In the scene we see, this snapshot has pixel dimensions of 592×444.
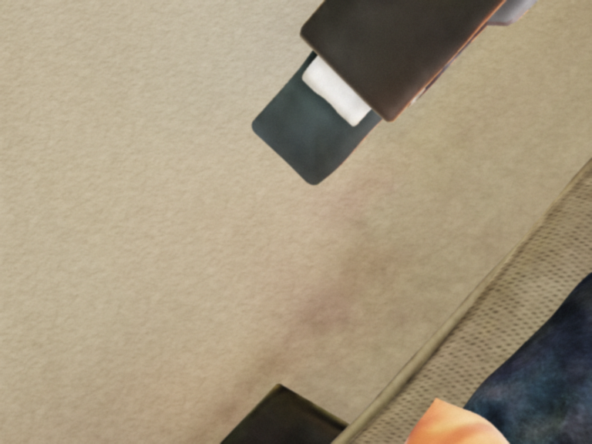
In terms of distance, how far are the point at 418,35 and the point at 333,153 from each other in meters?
0.066

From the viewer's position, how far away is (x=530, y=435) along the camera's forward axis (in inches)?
22.52

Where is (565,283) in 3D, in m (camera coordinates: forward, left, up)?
(0.762, -0.112, -0.025)

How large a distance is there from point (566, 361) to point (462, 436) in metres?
0.082

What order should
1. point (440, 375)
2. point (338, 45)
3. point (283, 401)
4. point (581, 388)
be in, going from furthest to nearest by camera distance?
point (283, 401) > point (440, 375) > point (581, 388) > point (338, 45)

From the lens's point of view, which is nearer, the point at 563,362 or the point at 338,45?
the point at 338,45

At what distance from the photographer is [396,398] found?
0.754 meters

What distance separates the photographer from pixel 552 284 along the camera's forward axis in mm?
764

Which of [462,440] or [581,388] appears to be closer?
[462,440]

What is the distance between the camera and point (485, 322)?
0.764 metres

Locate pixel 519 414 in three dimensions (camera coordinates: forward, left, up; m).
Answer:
(0.574, -0.070, -0.060)

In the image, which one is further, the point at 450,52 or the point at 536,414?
the point at 536,414

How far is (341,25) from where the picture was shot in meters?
0.370

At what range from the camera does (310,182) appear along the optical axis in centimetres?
42.8

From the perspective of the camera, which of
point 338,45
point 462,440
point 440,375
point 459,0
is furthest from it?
point 440,375

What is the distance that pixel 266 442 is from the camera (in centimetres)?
113.4

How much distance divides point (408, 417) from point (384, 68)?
0.385m

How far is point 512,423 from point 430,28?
0.243 meters

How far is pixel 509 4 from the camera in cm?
38.7

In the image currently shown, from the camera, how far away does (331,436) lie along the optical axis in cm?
113.6

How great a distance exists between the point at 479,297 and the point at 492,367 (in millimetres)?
45

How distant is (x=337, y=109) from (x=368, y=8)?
0.136 feet

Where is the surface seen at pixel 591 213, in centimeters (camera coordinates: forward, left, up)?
(78.6, -12.7, 0.3)
